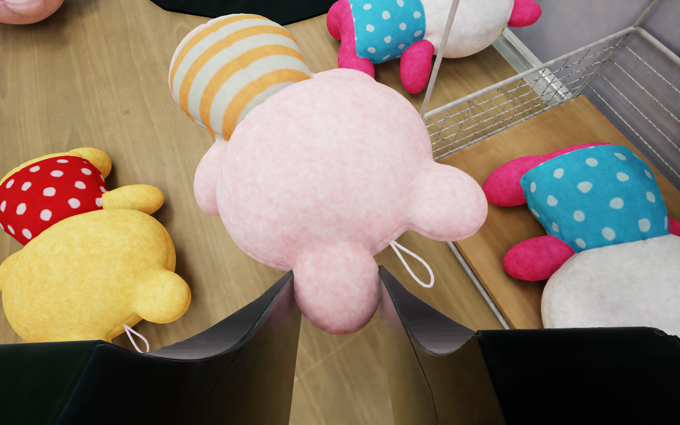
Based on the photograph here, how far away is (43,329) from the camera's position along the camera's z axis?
0.206 m

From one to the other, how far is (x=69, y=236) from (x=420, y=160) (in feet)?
0.751

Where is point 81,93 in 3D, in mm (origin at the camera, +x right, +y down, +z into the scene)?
(-294, -135, 375)

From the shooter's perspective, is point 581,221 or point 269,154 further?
point 581,221

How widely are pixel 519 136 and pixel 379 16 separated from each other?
16.8cm

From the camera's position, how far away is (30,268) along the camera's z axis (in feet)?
0.680

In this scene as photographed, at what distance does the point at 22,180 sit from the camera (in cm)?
25.5

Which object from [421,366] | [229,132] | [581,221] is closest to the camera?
[421,366]

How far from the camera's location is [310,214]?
12.7 centimetres

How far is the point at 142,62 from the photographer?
15.29 inches

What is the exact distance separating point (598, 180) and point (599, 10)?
18.8 cm

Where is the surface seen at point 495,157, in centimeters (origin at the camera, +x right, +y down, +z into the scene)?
(13.8, -4.9, 29.3)

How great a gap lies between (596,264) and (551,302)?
0.035 metres

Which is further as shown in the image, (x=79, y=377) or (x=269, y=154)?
(x=269, y=154)

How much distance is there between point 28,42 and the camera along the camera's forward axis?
0.412 meters

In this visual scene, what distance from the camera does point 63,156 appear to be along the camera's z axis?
279 mm

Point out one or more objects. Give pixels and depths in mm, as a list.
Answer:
- yellow stuffed toy (109, 261): 217 mm
- pink stuffed toy (273, 157): 129 mm

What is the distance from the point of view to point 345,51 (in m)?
0.317
